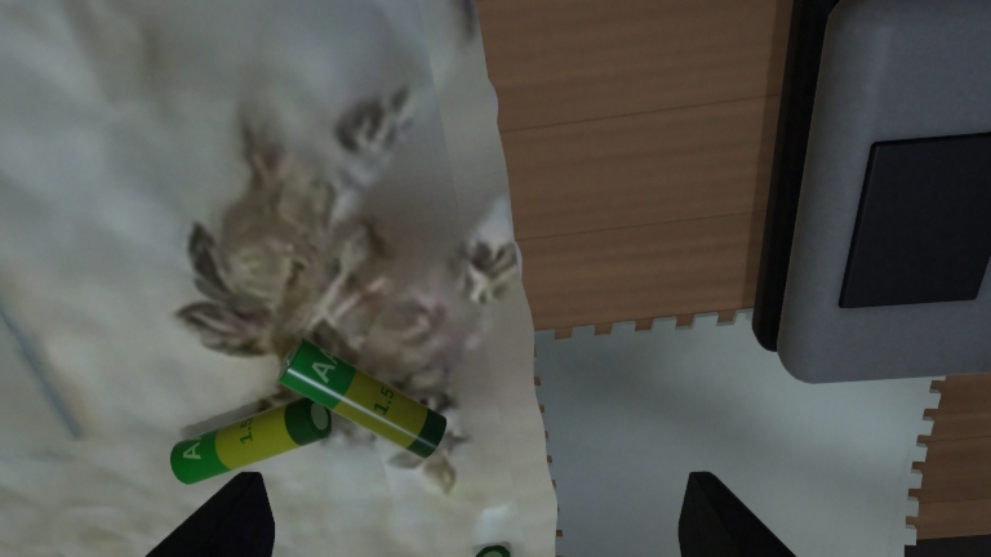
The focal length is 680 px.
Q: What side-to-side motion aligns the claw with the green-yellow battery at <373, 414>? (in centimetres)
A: Left by 3.2 cm
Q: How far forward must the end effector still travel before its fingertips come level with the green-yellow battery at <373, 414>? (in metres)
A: About 0.073 m
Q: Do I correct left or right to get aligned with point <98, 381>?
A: Left
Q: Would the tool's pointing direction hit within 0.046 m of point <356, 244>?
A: Yes
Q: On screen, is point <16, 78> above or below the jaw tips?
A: Above
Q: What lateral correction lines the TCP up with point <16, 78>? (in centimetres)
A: Left by 10.8 cm
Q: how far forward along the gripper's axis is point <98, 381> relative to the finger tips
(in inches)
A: About 3.5 in
